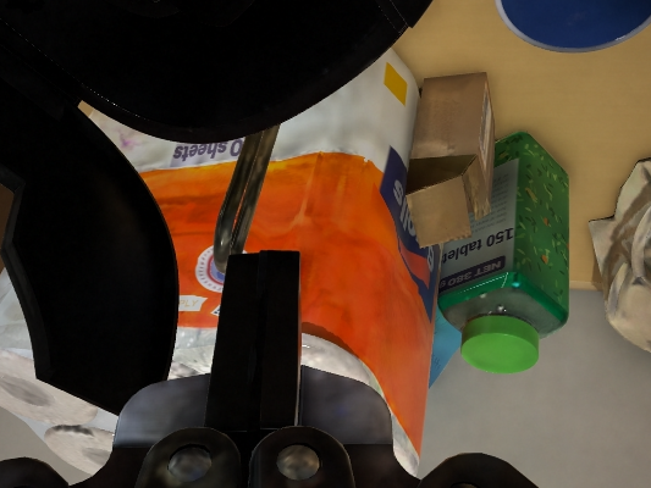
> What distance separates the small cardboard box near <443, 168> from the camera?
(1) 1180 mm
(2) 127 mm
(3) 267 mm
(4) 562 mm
4
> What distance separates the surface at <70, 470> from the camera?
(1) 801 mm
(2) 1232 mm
1
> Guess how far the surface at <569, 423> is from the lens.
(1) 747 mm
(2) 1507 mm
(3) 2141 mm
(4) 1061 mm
1
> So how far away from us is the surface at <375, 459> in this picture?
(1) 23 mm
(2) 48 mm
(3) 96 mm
3
